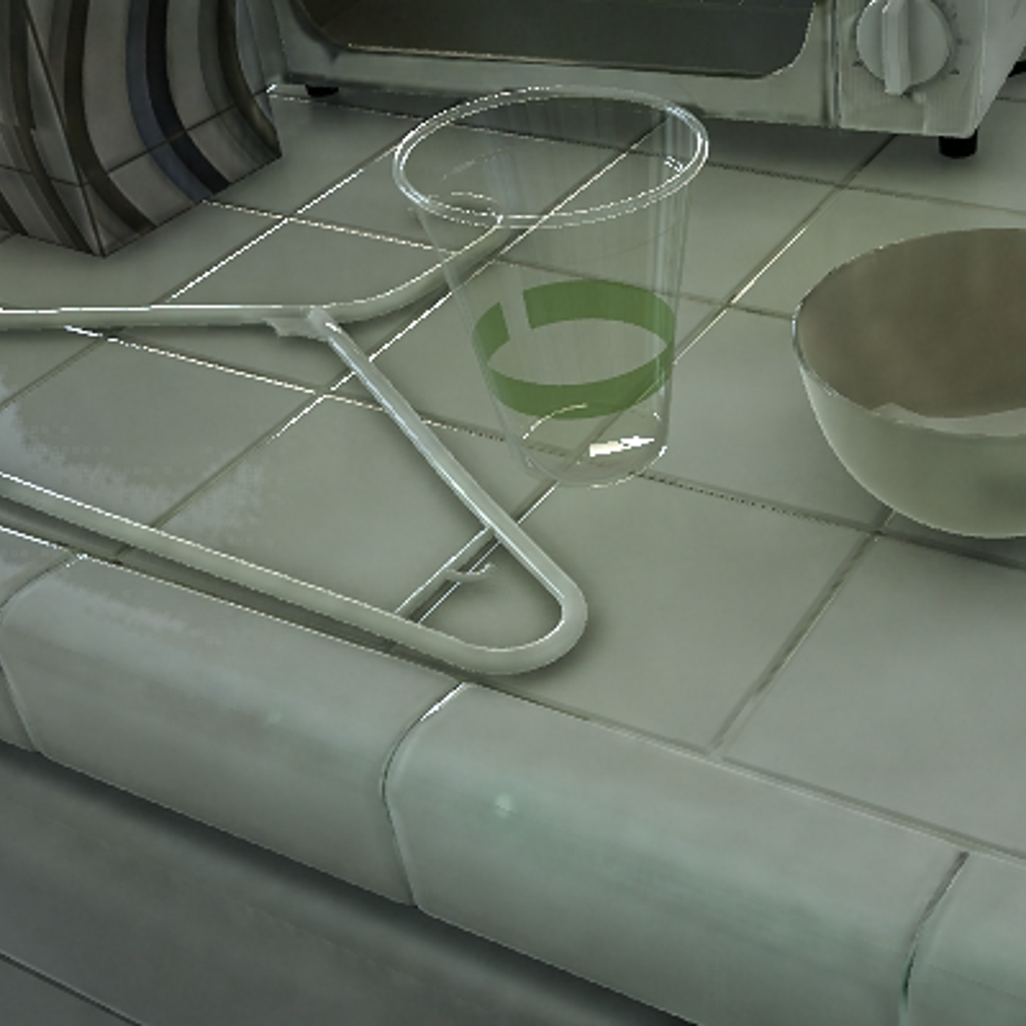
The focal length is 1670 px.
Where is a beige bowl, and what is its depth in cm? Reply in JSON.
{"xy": [999, 342], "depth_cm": 57.2}
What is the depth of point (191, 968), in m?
0.561
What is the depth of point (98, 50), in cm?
69.6
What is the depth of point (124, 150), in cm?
72.1
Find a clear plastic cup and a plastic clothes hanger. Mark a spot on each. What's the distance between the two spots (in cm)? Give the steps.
Clear plastic cup: pixel (604, 180), depth ≈ 56.3 cm
Plastic clothes hanger: pixel (309, 596), depth ≈ 51.6 cm
Gap across the image ≈ 16.3 cm
Depth gap = 56.3 - 51.6 = 4.7 cm
Distance = sqrt(gap across the image^2 + depth gap^2) = sqrt(16.3^2 + 4.7^2) = 17.0 cm
